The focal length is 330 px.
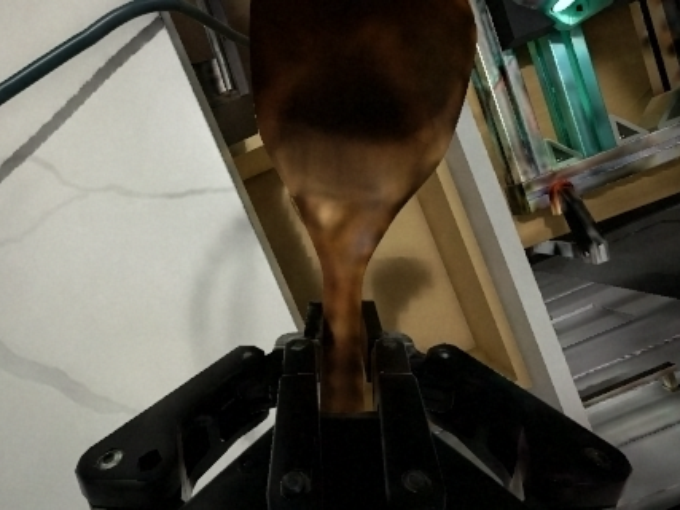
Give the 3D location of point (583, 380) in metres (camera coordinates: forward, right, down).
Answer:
(0.494, 0.358, 0.184)

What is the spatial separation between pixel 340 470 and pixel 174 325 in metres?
0.197

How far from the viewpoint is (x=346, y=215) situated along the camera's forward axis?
15.3 centimetres

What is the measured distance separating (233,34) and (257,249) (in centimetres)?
18.7

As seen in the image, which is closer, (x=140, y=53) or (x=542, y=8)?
(x=140, y=53)

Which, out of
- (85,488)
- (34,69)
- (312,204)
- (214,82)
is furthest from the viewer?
(214,82)

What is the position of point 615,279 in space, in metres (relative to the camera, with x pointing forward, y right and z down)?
(0.746, 0.610, 0.055)

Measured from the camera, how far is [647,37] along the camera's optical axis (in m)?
0.397

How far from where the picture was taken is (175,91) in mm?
222

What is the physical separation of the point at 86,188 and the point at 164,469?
8.86 inches

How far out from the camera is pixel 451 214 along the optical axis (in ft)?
1.126

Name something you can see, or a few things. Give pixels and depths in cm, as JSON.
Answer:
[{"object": "grey panel", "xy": [594, 333], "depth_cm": 60.2}]

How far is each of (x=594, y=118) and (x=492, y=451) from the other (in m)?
0.428

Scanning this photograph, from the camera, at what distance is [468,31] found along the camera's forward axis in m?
0.089

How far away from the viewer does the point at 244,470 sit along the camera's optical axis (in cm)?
7.7

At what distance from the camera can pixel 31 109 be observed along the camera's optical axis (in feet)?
0.723

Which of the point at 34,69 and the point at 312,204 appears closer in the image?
the point at 312,204

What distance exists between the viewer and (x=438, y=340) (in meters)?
0.453
